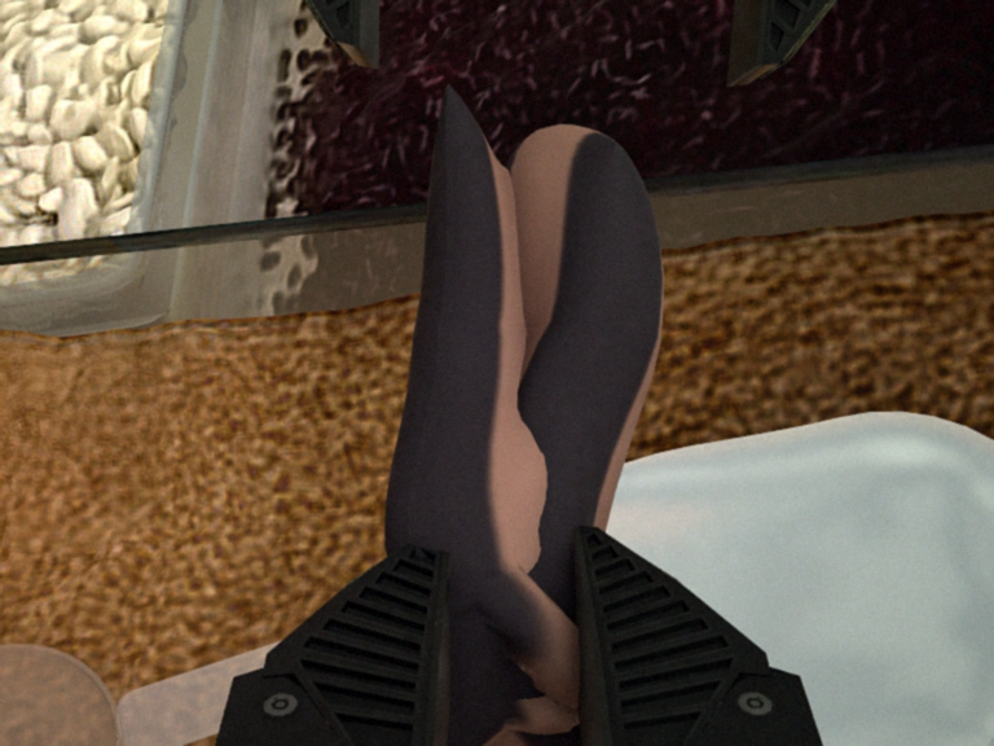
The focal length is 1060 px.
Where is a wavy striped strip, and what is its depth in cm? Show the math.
Pixel: (584, 336)
Edge pixels: (403, 409), (631, 440)
Apparent span = √((631 - 403)² + (440 - 409)²) = 230 px
Actual span ≈ 4.5 cm
Depth = focal length · actual span / apparent span = 1060 · 4.5 / 230 = 20.7 cm
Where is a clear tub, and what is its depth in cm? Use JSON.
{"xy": [185, 36], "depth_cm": 54.4}
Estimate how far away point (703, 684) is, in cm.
15.0
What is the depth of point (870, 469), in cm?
30.2
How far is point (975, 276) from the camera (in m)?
0.365
